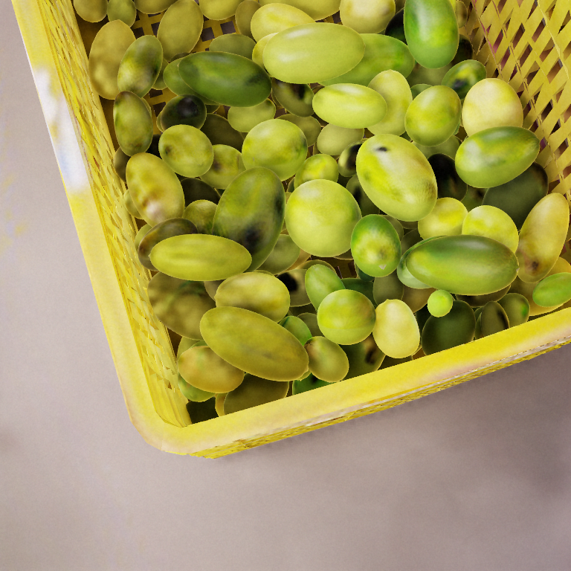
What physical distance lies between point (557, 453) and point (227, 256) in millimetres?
334

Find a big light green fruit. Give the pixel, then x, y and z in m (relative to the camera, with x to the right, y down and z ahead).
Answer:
[323,221], at (0.027, -0.046, 0.660)

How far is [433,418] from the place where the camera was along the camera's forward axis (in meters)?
0.770

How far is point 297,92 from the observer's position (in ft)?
2.391

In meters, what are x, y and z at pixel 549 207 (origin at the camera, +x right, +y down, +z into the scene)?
(0.193, -0.057, 0.675)

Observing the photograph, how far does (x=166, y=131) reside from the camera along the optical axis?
715mm

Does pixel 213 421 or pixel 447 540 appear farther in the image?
pixel 447 540

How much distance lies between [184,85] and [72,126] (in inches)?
8.59

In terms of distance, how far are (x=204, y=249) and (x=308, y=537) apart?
0.266 m

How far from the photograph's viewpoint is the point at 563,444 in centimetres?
76.5

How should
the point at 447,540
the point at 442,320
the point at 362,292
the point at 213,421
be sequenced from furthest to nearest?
the point at 447,540
the point at 362,292
the point at 442,320
the point at 213,421

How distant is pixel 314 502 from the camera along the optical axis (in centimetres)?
75.6

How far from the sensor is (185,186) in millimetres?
740

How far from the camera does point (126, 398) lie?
51.7cm

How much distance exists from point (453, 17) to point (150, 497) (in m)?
0.455

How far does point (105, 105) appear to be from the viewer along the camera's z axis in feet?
2.668

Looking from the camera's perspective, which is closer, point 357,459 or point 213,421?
point 213,421

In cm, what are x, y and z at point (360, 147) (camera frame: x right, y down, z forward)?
(5.7, -10.6, 70.7)
